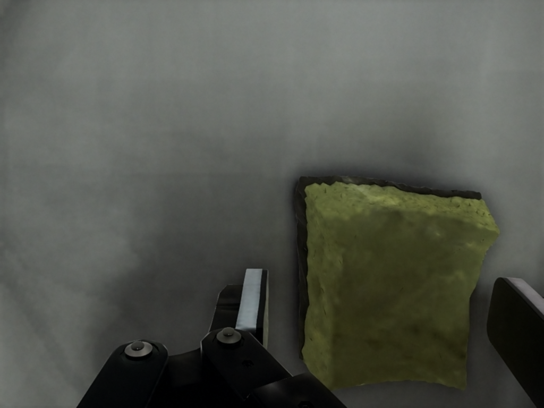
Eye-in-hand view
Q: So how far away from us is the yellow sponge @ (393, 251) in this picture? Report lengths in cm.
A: 15.0cm.
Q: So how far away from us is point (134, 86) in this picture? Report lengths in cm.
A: 15.7cm.
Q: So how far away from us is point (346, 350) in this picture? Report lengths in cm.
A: 15.9cm.
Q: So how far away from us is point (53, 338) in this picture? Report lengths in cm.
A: 18.4cm.
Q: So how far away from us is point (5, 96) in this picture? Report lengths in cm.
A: 15.8cm.
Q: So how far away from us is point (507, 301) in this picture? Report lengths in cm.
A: 14.5cm.
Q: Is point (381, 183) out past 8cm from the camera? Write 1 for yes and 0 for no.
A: 1
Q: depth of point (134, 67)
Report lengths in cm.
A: 15.5cm.
